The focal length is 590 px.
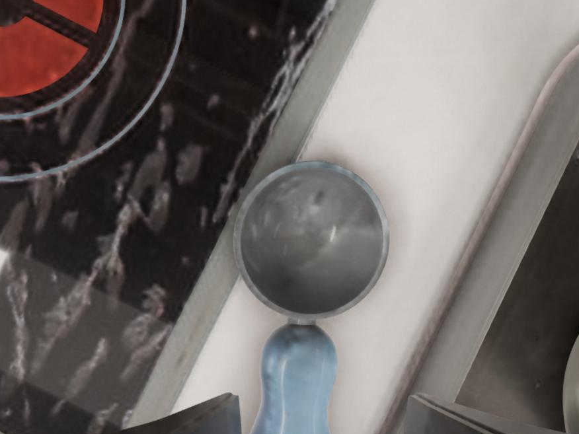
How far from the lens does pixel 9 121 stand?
0.486ft

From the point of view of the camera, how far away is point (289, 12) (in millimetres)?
150

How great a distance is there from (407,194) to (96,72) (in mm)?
84

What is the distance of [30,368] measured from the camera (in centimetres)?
14.6

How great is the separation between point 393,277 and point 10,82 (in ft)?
0.354

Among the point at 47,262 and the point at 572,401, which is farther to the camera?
the point at 572,401

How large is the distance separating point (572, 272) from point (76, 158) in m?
0.177

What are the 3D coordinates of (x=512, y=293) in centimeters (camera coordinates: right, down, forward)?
(8.3, 2.9, 21.8)

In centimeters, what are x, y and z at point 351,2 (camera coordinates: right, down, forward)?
(1.6, -5.4, 15.0)

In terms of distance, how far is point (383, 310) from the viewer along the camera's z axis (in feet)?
0.500

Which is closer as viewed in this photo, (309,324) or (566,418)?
(309,324)

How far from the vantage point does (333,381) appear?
0.136 meters

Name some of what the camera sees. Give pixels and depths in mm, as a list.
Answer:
- blue handled spoon (307, 237): 152 mm

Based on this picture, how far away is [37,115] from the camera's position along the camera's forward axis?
0.148m

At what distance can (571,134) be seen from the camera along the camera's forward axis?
0.490ft

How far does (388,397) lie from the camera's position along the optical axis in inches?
5.97

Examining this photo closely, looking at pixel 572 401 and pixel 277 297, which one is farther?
pixel 572 401

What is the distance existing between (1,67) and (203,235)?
6.5 centimetres
